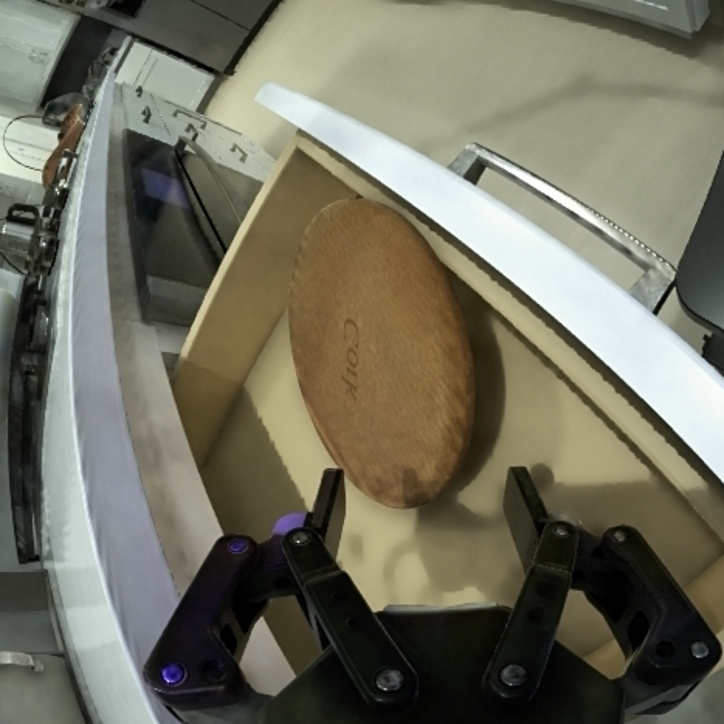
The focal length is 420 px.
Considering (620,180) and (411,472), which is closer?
(411,472)

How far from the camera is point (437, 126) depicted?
1.244m

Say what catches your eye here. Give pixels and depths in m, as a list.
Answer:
- hob grate (24, 391): 0.361 m
- brown oval board (375, 406): 0.236 m
- grey pan rack (20, 594): 0.439 m
- pot (45, 675): 0.304 m

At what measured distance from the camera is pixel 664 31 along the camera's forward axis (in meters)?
0.708

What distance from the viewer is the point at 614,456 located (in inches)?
7.11

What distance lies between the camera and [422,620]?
0.092 meters

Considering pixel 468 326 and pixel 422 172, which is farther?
pixel 468 326

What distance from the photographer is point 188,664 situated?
7.6 cm

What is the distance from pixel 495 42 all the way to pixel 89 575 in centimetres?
163.4

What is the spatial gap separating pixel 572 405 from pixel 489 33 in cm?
153.5

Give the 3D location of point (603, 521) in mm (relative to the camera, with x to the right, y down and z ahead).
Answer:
(121, 82, 179)

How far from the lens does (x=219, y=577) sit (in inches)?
4.07

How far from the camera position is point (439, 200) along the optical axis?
0.471ft

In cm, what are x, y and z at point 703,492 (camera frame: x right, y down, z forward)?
(10.6, 4.2, 9.8)

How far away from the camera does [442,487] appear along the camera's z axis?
20.0cm

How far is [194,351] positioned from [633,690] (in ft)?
1.212

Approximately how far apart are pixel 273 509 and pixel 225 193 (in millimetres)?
490

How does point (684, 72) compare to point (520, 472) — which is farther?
point (684, 72)
